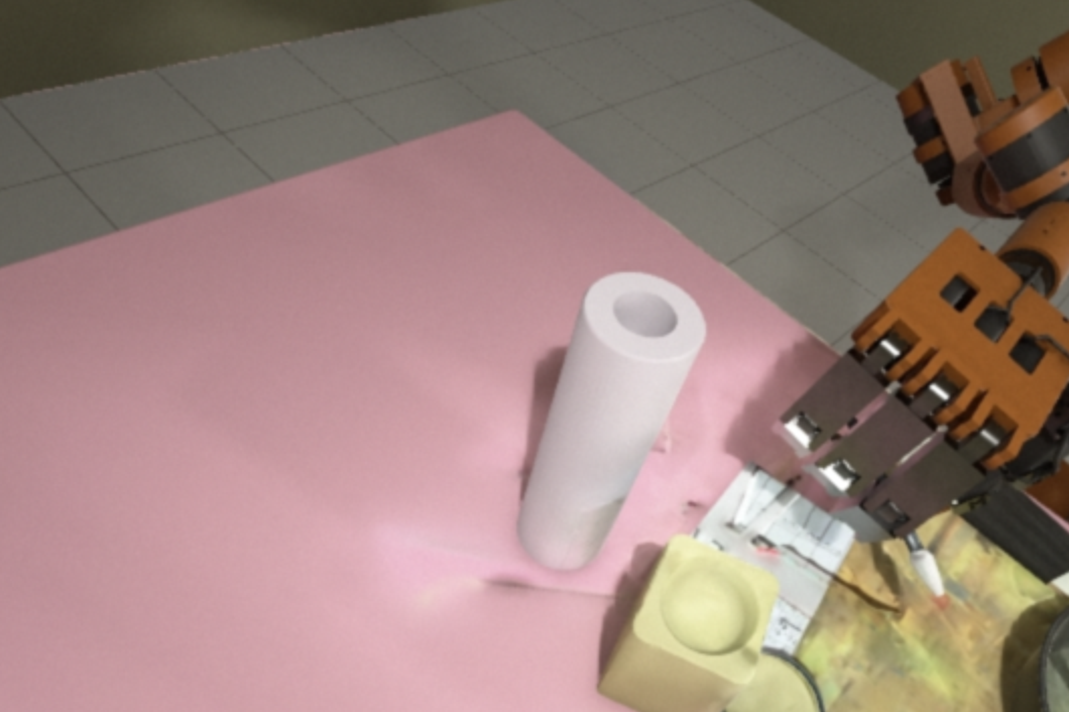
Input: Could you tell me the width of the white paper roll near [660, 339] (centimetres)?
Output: 6.7
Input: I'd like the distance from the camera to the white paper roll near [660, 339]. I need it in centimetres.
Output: 36.9
